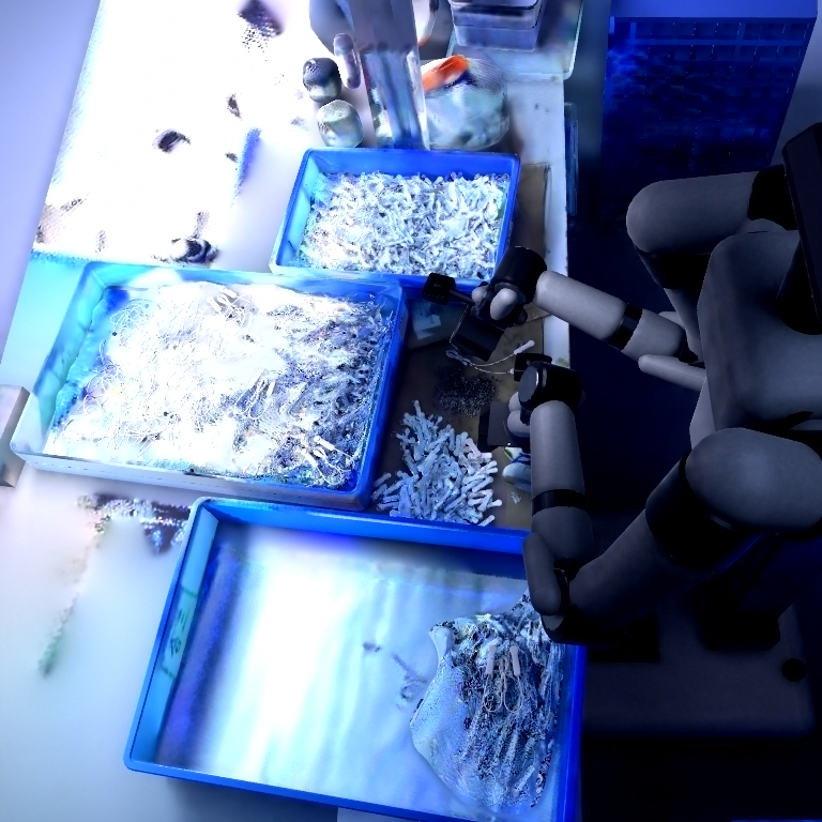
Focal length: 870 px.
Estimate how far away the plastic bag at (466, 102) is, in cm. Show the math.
Actual span ≈ 16.2 cm
Opposite edges: (464, 70), (469, 148)
Span in the image = √((469 − 464)² + (148 − 70)²) = 78 px
Depth = focal length × actual span ÷ span in the image = 870 × 16.2 ÷ 78 = 180.7 cm
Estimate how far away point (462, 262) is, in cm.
154.3
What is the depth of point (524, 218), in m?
1.644
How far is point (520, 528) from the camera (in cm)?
137.8
